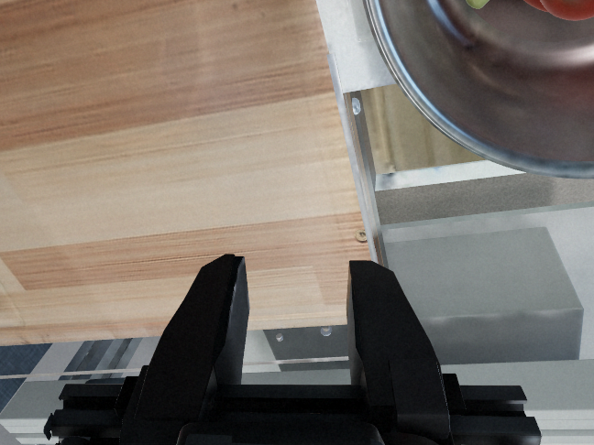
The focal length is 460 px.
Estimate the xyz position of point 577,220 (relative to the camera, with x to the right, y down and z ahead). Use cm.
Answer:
(34.7, -0.3, 56.0)

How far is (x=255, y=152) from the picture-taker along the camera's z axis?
20.9 cm

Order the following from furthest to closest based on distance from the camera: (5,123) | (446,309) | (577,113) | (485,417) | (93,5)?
(446,309)
(5,123)
(93,5)
(577,113)
(485,417)

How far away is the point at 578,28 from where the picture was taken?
0.450 ft

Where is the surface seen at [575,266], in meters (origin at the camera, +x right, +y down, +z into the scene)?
(0.369, 0.059, 0.602)

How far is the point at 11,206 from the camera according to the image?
254mm

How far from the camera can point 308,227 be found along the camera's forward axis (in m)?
0.229

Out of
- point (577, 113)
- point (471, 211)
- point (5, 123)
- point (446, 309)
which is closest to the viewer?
point (577, 113)

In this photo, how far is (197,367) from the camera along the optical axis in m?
0.098

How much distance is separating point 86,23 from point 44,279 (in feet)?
0.541

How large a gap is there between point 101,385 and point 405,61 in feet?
0.332

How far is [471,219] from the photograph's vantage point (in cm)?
58.8

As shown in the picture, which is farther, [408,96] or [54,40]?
[54,40]

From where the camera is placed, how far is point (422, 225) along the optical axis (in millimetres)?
605

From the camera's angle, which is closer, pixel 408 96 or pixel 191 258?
pixel 408 96

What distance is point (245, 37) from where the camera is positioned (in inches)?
7.05

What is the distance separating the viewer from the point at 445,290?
52.8 centimetres

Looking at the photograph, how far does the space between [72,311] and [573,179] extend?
741 millimetres

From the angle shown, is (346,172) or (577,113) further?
(346,172)

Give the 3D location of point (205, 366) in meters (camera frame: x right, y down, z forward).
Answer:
(-0.019, 0.030, 0.098)

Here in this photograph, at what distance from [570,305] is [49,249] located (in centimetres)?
46.9

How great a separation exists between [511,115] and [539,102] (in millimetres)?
14

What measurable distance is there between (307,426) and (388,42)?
0.272ft
